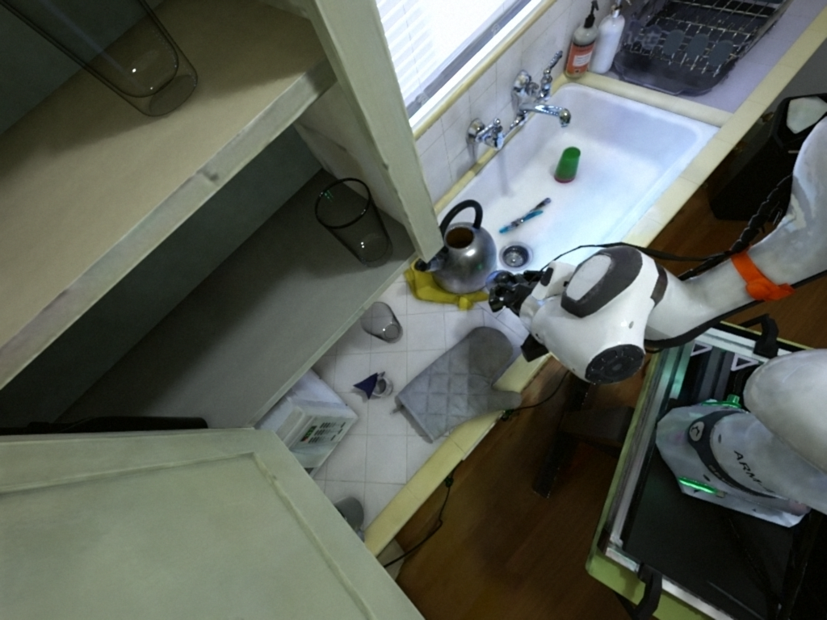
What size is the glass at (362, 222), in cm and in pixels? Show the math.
Real span: about 14.2 cm
Edge pixels: (325, 187), (392, 251)
Apparent span = sqrt((392 - 325)^2 + (251 - 187)^2) = 93 px
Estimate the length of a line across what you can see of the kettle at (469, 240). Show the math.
Real span: about 24.5 cm
Edge pixels: (459, 294), (477, 201)
Apparent span = sqrt((477 - 459)^2 + (294 - 201)^2) = 95 px
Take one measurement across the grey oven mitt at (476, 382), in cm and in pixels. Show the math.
Real span: about 28.6 cm
Edge pixels: (421, 428), (512, 353)
Apparent span = sqrt((512 - 421)^2 + (428 - 353)^2) = 118 px
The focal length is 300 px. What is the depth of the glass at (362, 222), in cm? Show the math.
Distance from the camera = focal length * real span / apparent span = 300 * 14.2 / 93 = 45.8 cm
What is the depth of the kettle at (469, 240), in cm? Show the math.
Distance from the camera = focal length * real span / apparent span = 300 * 24.5 / 95 = 77.4 cm
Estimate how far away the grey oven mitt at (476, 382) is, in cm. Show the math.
Distance from the camera = focal length * real span / apparent span = 300 * 28.6 / 118 = 72.7 cm
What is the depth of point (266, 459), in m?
0.41
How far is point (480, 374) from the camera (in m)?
0.73
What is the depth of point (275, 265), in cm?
57.6
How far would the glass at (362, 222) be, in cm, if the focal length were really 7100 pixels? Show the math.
Distance from the camera = focal length * real span / apparent span = 7100 * 14.2 / 93 = 1084.1 cm
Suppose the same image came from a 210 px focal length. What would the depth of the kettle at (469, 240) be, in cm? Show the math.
Distance from the camera = focal length * real span / apparent span = 210 * 24.5 / 95 = 54.2 cm
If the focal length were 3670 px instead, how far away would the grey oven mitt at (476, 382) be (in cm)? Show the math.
Distance from the camera = focal length * real span / apparent span = 3670 * 28.6 / 118 = 889.5 cm
